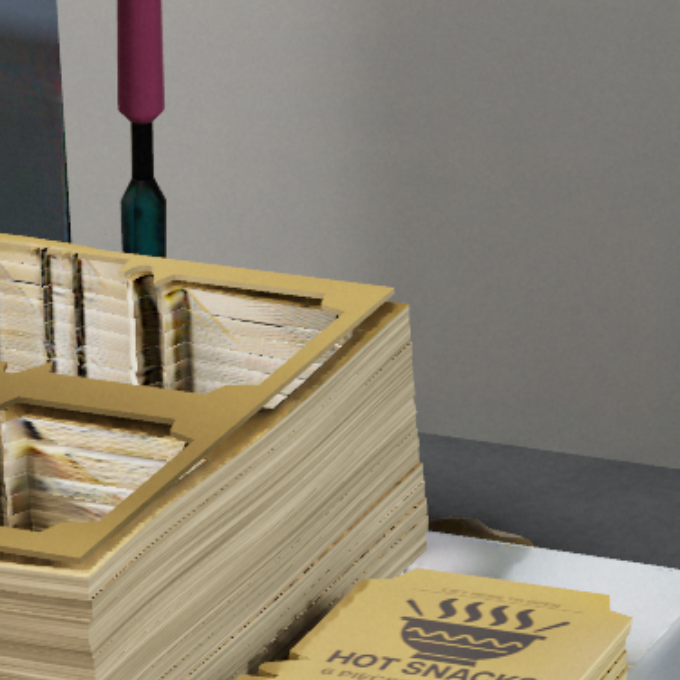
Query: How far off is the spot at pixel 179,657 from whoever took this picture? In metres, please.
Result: around 3.55 meters
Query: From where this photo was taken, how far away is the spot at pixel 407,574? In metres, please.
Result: around 3.71 meters
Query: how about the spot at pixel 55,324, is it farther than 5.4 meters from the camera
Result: no
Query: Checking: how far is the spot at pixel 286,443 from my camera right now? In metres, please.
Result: around 3.66 meters
